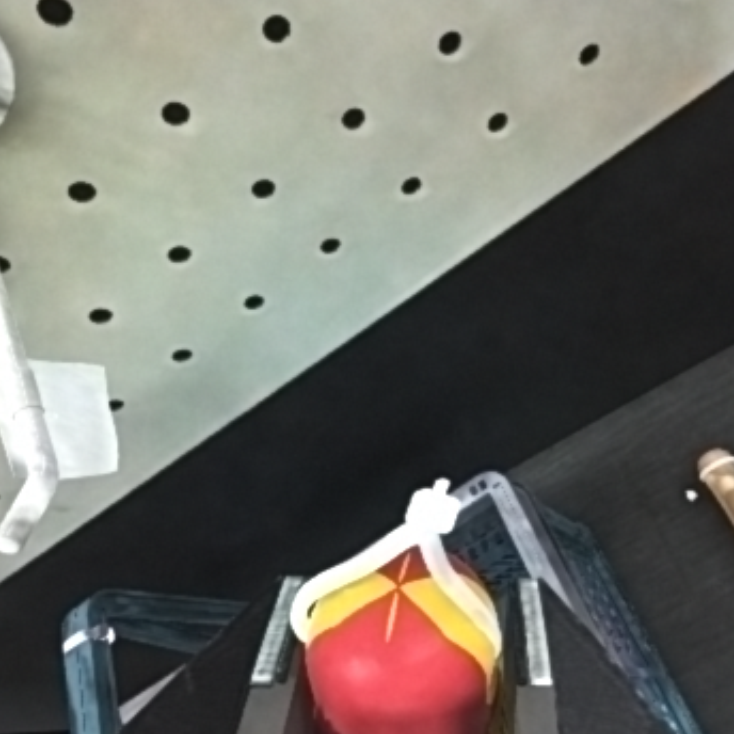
which one is more distant the spot at pixel (393,167) or the spot at pixel (357,278)
I'd go with the spot at pixel (357,278).
How far does the camera sit from the spot at pixel (11,250)?
Estimated at 184 mm.
Determine whether the spot at pixel (252,161) is positioned at a distance of less than 300 mm from the camera. Return a boolean.
True
Need depth of the spot at pixel (675,9) from the camera.
Its depth is about 184 mm.
Camera-to-spot at pixel (133,152) range?
The spot at pixel (133,152) sits about 173 mm away.
How far do you reckon the spot at pixel (43,235) is from the spot at pixel (675,9)?
Roughly 168 mm.
